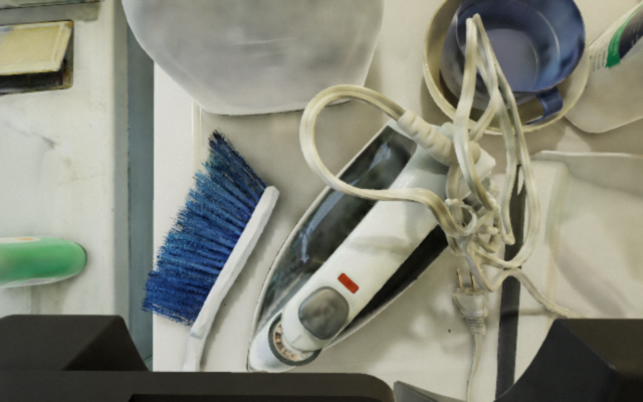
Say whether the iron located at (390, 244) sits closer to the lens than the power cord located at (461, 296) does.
yes

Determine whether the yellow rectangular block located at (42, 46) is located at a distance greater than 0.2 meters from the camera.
yes

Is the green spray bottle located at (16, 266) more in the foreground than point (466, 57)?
no

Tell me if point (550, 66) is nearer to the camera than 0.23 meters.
no

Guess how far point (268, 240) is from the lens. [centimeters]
31.0 centimeters

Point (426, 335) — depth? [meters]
0.299 meters

